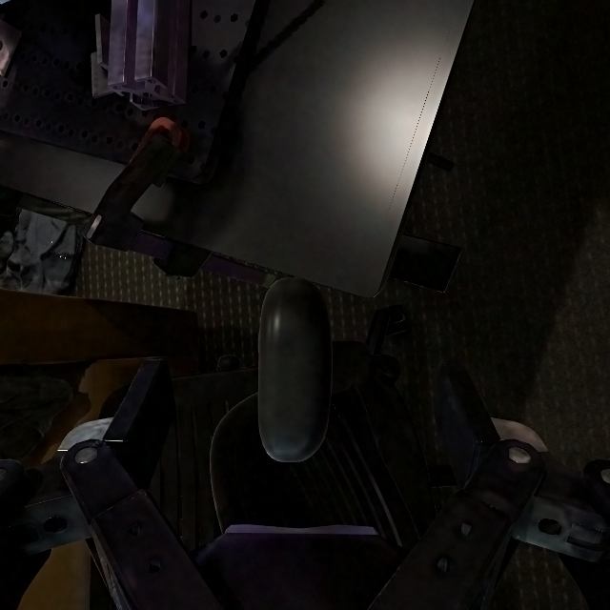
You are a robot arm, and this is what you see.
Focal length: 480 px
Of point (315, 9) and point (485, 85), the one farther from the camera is point (485, 85).
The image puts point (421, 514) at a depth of 0.533 metres.
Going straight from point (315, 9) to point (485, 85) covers 0.811 metres.
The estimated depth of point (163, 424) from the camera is 0.146 metres.
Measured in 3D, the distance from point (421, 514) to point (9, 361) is 0.559 metres.
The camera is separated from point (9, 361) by 0.635 metres.
